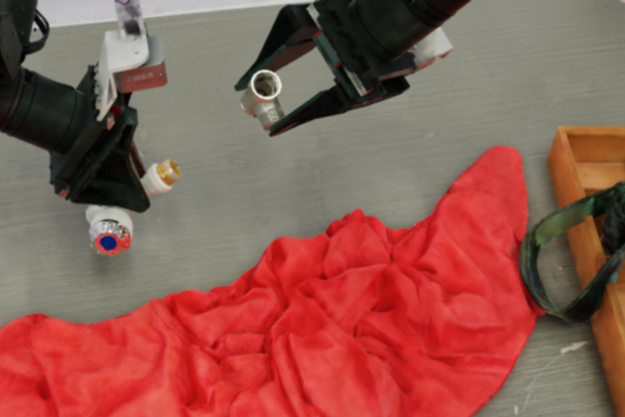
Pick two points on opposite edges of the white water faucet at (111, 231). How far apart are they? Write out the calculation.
Physical size ≈ 3.8 cm
Edge pixels: (89, 231), (132, 231)
Size in pixels = 132 − 89 = 43 px
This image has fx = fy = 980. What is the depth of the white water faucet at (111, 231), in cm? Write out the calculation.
Distance from the camera = focal length × physical size ÷ size in pixels = 980 × 3.8 ÷ 43 = 86.6 cm
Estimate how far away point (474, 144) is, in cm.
104.9
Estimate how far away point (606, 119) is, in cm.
107.4
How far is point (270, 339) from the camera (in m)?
0.847
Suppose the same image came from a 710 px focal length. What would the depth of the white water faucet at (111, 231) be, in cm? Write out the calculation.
Distance from the camera = focal length × physical size ÷ size in pixels = 710 × 3.8 ÷ 43 = 62.7 cm
